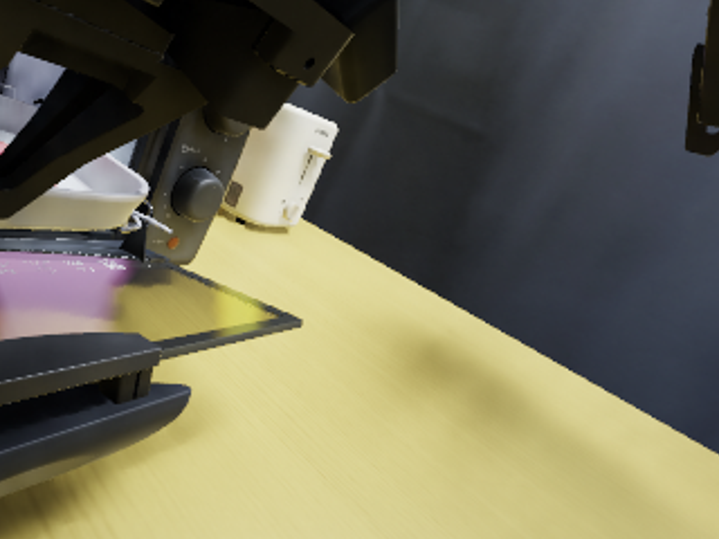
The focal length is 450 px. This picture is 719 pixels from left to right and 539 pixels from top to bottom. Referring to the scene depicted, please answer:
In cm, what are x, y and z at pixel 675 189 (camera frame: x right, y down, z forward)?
(54.7, -16.6, 106.6)

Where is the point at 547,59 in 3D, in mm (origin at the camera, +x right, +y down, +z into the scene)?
(345, -439, 1038)

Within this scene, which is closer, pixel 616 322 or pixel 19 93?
pixel 19 93

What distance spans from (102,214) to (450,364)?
1.241 ft

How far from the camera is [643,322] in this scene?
1.13 meters

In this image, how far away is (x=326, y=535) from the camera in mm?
206

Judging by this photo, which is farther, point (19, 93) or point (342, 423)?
point (19, 93)

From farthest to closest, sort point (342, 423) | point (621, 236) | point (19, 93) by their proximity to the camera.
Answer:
1. point (621, 236)
2. point (19, 93)
3. point (342, 423)

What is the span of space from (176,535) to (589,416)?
449 millimetres

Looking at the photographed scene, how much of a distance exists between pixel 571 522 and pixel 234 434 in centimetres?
21.1

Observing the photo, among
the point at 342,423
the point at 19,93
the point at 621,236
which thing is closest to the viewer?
the point at 342,423

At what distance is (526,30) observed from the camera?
103.1 cm

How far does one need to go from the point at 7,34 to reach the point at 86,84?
0.05 meters

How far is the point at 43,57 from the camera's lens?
76mm

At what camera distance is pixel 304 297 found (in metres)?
0.44

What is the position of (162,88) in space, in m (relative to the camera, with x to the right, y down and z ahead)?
(-0.048, -0.044, 0.095)

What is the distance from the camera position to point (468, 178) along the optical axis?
1.10 m

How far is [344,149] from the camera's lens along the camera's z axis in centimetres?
112.5

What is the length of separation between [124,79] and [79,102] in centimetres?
2.9

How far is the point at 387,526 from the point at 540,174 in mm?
968

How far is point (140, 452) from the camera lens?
0.595 feet

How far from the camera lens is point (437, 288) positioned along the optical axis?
3.811 ft

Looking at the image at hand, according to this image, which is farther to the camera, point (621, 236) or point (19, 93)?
point (621, 236)
